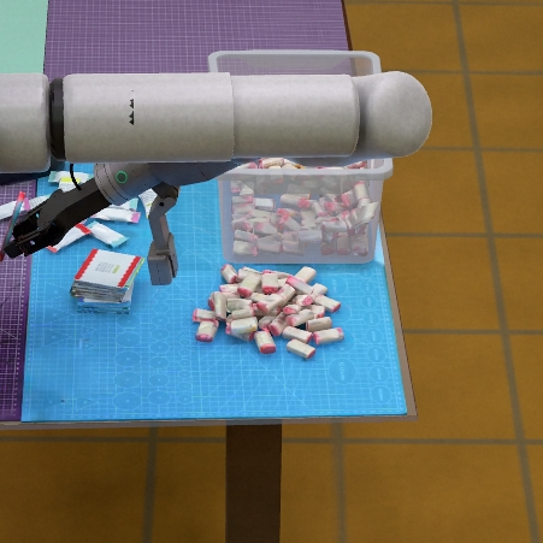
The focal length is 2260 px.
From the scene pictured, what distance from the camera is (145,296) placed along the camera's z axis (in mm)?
2804

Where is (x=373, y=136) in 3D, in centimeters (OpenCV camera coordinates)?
(10.3, -13.6, 227.6)

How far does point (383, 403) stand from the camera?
2631 millimetres

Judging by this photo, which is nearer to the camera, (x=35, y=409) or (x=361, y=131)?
(x=361, y=131)

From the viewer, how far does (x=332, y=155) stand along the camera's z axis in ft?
7.529

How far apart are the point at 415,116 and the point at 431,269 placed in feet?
6.528

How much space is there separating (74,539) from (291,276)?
100.3 cm

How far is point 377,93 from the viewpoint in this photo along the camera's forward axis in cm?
227.3

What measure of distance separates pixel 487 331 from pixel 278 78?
6.233ft

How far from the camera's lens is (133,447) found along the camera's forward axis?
382.0 centimetres

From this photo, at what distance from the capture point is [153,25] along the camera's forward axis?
11.129 ft

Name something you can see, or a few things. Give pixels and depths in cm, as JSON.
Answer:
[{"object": "clear plastic bin", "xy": [254, 218], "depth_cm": 281.5}, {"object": "candy", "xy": [207, 328], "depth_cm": 273.1}]

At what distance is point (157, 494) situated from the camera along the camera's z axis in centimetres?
372.2

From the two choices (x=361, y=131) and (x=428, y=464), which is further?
(x=428, y=464)

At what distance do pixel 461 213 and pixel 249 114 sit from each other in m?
2.214

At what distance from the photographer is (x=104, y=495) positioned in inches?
146.33

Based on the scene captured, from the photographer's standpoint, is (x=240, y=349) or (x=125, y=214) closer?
(x=240, y=349)

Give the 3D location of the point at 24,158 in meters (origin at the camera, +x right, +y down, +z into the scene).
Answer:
(-0.245, -0.112, 2.238)
